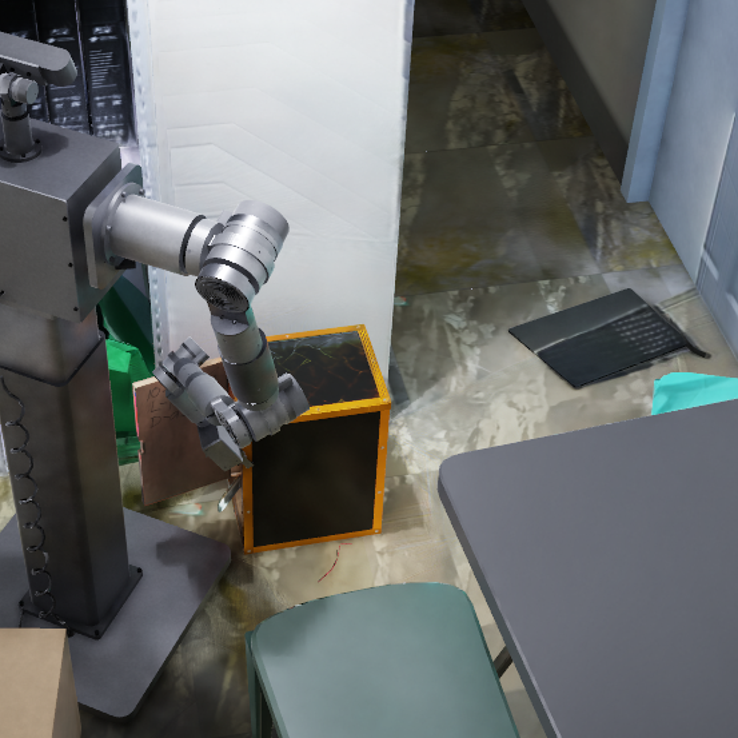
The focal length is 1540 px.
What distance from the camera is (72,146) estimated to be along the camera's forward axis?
8.085 ft

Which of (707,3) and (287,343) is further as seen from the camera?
(707,3)

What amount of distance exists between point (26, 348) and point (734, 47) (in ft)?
6.347

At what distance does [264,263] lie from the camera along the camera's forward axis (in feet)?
7.848

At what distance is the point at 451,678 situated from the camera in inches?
103.76

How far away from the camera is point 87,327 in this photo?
8.903 feet

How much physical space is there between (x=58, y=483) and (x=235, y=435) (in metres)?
0.418

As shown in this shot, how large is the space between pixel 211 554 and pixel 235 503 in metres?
0.161

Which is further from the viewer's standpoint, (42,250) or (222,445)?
(222,445)

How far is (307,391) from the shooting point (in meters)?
3.148

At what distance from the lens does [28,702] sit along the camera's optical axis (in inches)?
105.45

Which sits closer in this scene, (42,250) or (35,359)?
(42,250)

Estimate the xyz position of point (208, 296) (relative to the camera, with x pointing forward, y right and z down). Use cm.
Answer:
(240.9, -25.2, -11.3)

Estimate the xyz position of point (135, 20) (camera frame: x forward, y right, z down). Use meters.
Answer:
(2.774, -0.423, -0.631)

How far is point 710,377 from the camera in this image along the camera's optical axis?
3.207 meters

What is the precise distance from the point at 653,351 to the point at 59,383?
1.739 m

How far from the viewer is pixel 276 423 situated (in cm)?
267.9

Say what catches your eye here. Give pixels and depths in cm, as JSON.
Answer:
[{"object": "green chair", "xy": [411, 687], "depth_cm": 262.2}, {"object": "black rectangular slab", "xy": [601, 335], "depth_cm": 391.8}]
